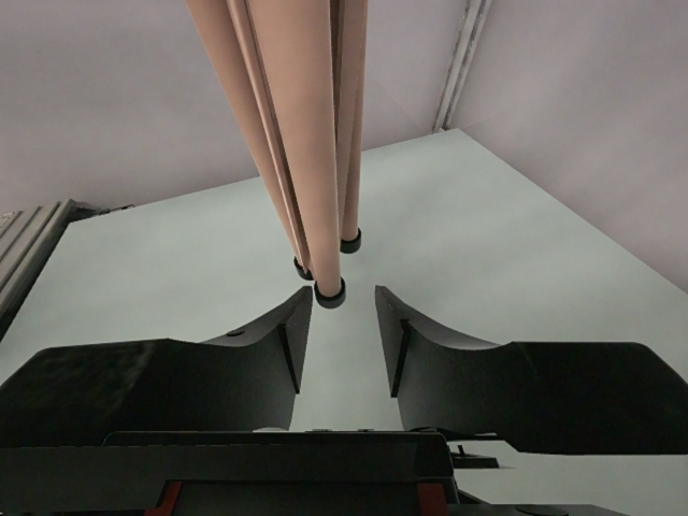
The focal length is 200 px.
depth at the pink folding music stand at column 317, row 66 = 38 mm.
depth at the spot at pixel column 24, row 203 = 348 mm.
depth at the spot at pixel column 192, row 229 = 304 mm.
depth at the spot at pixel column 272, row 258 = 266 mm.
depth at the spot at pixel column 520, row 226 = 270 mm.
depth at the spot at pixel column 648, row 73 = 205 mm.
